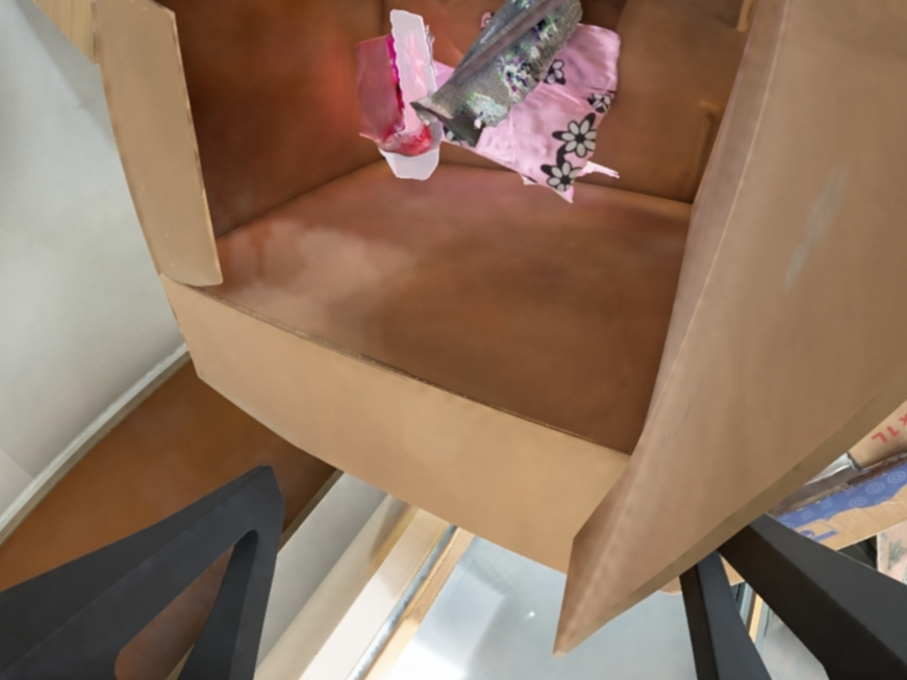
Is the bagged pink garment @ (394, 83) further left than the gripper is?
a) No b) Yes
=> b)
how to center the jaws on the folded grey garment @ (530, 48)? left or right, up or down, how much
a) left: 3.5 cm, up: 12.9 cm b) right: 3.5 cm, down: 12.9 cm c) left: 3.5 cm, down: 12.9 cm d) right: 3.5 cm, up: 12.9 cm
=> d)
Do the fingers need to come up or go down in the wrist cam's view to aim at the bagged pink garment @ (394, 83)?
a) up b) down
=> a)
